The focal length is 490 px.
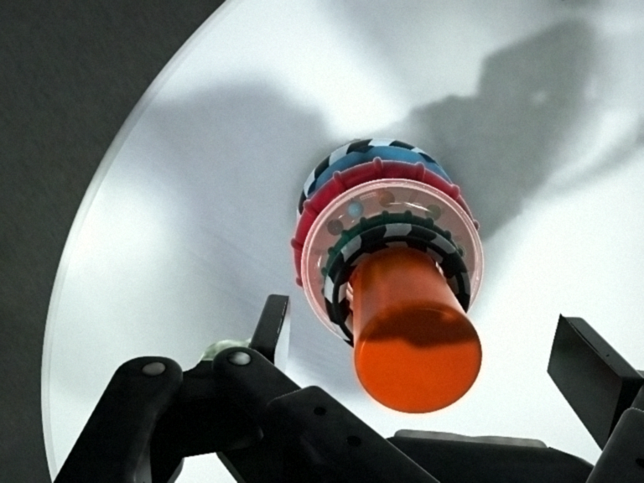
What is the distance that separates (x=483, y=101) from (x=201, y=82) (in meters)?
0.181

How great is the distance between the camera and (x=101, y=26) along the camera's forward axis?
4.281ft

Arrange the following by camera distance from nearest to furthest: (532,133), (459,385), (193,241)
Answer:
(459,385) < (532,133) < (193,241)

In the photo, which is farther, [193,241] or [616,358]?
[193,241]

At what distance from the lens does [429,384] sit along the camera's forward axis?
6.15 inches

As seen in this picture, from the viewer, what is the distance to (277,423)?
0.092 meters

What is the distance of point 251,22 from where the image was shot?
0.305 meters

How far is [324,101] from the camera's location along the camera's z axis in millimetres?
317

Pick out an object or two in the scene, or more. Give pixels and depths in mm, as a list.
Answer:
- ring holder (400,335): 152 mm

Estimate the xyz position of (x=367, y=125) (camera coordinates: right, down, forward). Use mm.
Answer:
(30, -76, 320)

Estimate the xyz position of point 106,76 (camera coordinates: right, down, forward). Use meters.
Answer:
(-0.588, -0.451, 1.342)

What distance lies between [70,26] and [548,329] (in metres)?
1.415

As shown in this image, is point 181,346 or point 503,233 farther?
point 181,346

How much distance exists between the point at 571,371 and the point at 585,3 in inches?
9.85

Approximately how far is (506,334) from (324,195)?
8.07 inches

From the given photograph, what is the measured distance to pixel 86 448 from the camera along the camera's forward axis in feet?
0.277

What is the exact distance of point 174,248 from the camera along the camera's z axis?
35.0 centimetres

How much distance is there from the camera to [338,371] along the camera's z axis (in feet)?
1.229
